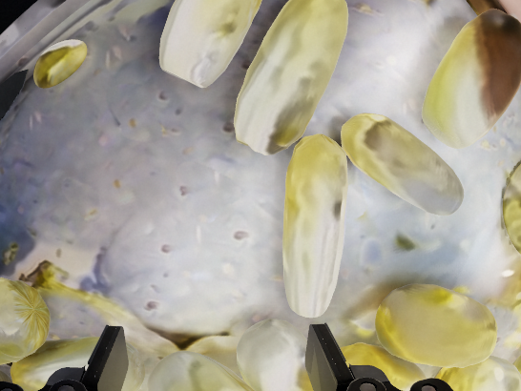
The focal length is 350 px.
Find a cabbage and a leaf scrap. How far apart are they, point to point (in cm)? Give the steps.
Cabbage: at (303, 206), depth ~ 21.1 cm
Leaf scrap: at (60, 60), depth ~ 23.2 cm
Gap across the image ~ 20.6 cm
Depth gap = 23.2 - 21.1 = 2.1 cm
Straight-line distance = sqrt(gap across the image**2 + depth gap**2) = sqrt(20.6**2 + 2.1**2) = 20.7 cm
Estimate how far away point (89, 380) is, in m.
0.091
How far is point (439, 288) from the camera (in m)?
0.225
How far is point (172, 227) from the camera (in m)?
0.261
